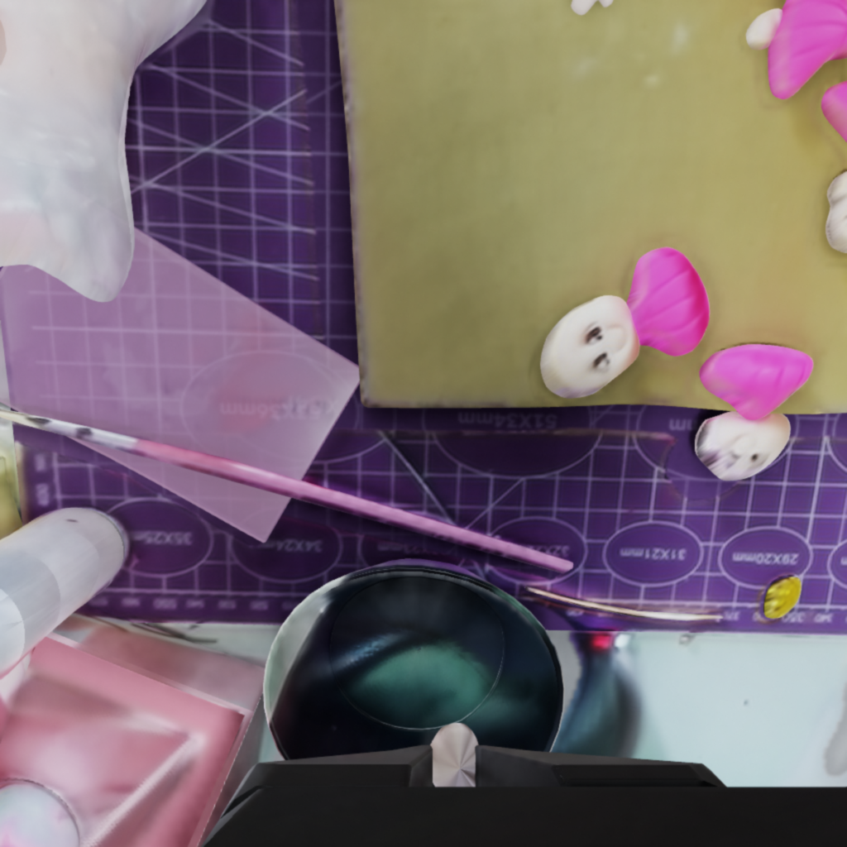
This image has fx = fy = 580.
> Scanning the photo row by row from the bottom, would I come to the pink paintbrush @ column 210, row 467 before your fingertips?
no
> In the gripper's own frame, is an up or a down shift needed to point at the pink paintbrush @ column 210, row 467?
up
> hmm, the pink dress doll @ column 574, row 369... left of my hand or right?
right
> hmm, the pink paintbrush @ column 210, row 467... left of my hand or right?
left
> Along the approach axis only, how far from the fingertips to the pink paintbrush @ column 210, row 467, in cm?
3.1 cm
